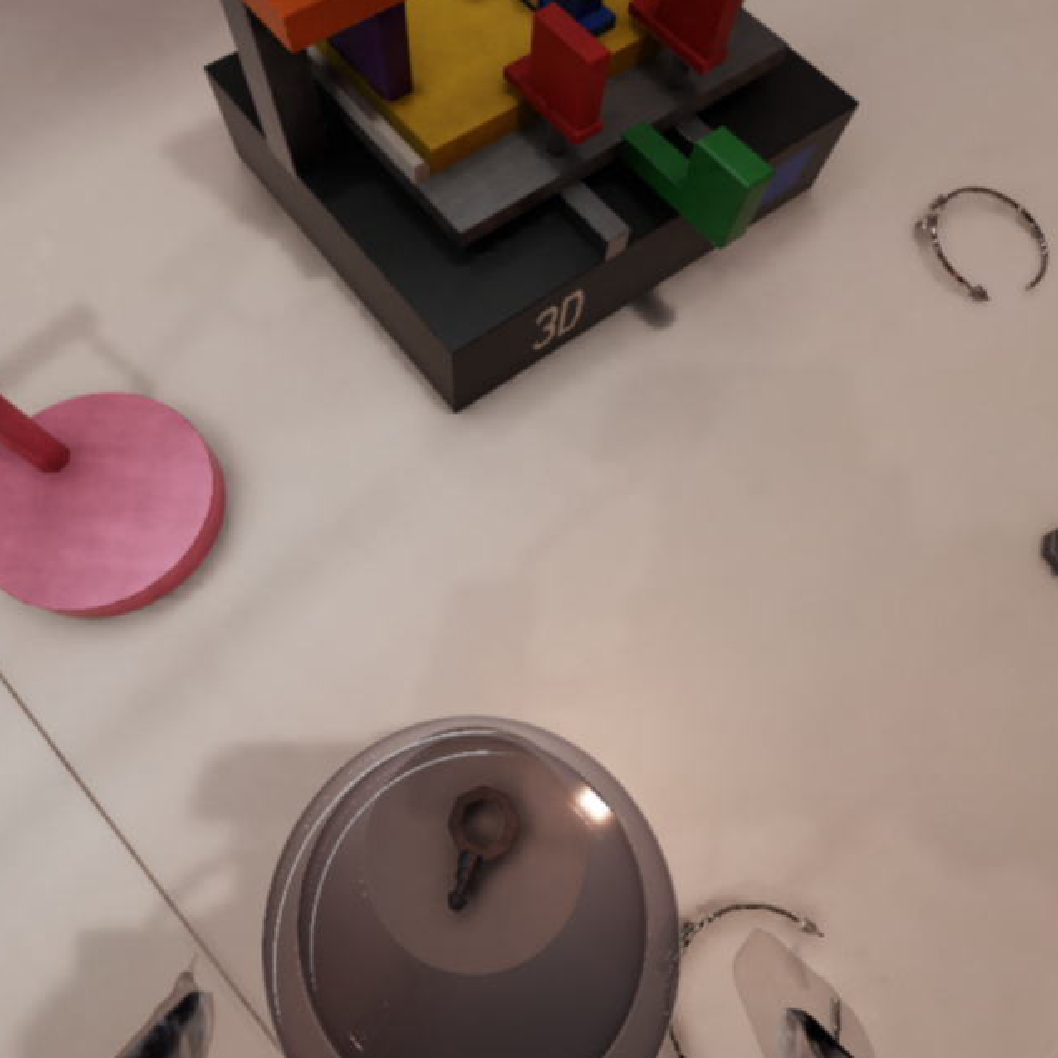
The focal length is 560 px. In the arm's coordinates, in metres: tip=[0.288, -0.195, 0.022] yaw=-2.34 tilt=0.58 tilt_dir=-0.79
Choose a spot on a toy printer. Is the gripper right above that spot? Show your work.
Toy printer: at (455, 288)
Going straight down, the gripper lands at: (482, 891)
Gap right in the picture ≈ -0.010 m
Gap up in the picture ≈ 0.195 m
Picture right, in the arm's axes = (cos(yaw), sin(yaw)) = (cos(-2.34), sin(-2.34)) = (-0.696, -0.718)
Picture up, in the arm's axes = (-sin(yaw), cos(yaw)) = (0.718, -0.696)
Move = gap right × picture right + gap up × picture up = -0.010 × (-0.696, -0.718) + 0.195 × (0.718, -0.696) = (0.147, -0.129) m
Goal = tip + move = (0.288, -0.195) + (0.147, -0.129) = (0.435, -0.324) m
Length of the move = √(0.147² + (-0.129)²) = 0.196 m
Lined up (within 0.02 m)? 0.196 ≥ 0.02, so no
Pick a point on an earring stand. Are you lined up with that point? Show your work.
Earring stand: at (100, 502)
Going straight down, the gripper lands at: (482, 891)
Gap right in the picture ≈ -0.133 m
Gap up in the picture ≈ 0.126 m
Picture right, in the arm's axes = (cos(yaw), sin(yaw)) = (cos(-2.34), sin(-2.34)) = (-0.696, -0.718)
Picture up, in the arm's axes = (-sin(yaw), cos(yaw)) = (0.718, -0.696)
Move = gap right × picture right + gap up × picture up = -0.133 × (-0.696, -0.718) + 0.126 × (0.718, -0.696) = (0.183, 0.008) m
Goal = tip + move = (0.288, -0.195) + (0.183, 0.008) = (0.471, -0.187) m
Length of the move = √(0.183² + 0.008²) = 0.183 m
Lined up (within 0.02 m)? 0.183 ≥ 0.02, so no
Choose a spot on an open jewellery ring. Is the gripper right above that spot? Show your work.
Open jewellery ring: at (975, 291)
Going straight down, the gripper lands at: (482, 891)
Gap right in the picture ≈ 0.205 m
Gap up in the picture ≈ 0.228 m
Picture right, in the arm's axes = (cos(yaw), sin(yaw)) = (cos(-2.34), sin(-2.34)) = (-0.696, -0.718)
Picture up, in the arm's axes = (-sin(yaw), cos(yaw)) = (0.718, -0.696)
Move = gap right × picture right + gap up × picture up = 0.205 × (-0.696, -0.718) + 0.228 × (0.718, -0.696) = (0.021, -0.306) m
Goal = tip + move = (0.288, -0.195) + (0.021, -0.306) = (0.309, -0.501) m
Length of the move = √(0.021² + (-0.306)²) = 0.307 m
Lined up (within 0.02 m)? 0.307 ≥ 0.02, so no
